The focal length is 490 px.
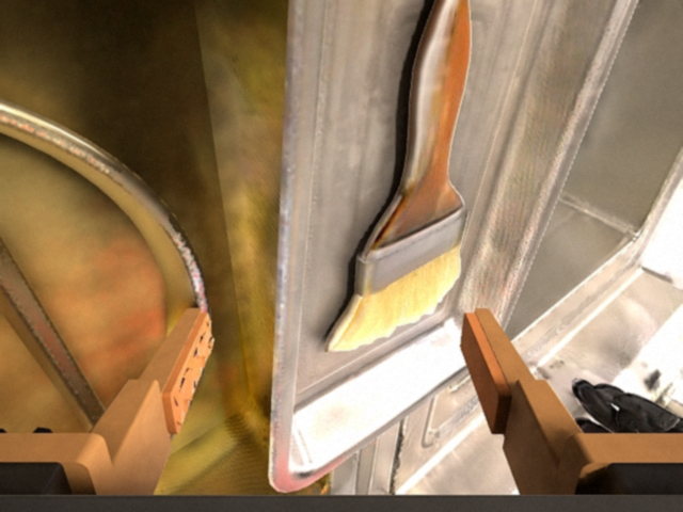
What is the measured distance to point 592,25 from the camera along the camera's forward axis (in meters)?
0.242

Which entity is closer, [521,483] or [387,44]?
[521,483]

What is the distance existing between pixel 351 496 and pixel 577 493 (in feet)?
0.130

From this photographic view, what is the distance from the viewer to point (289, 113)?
5.35 inches

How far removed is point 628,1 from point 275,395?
244 millimetres

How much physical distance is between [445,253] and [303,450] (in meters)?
0.136

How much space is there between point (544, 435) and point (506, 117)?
22.0 cm

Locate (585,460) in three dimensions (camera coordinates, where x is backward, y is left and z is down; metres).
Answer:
(-0.078, -0.039, 0.033)

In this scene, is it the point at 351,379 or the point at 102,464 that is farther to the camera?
the point at 351,379

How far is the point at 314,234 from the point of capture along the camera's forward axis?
0.708ft

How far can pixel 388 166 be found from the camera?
228 mm

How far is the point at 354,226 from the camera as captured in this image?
234 mm

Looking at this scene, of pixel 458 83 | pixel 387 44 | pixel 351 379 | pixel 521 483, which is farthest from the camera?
pixel 351 379

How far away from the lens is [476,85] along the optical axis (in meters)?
0.241

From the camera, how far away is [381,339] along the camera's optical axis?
1.011 feet

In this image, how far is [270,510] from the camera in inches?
2.57

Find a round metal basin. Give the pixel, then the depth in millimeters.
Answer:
(187,262), 293 millimeters

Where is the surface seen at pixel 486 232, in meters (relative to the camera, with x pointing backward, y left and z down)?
(-0.320, -0.095, -0.016)

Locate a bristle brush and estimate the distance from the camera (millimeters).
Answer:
[398, 280], 260 millimeters
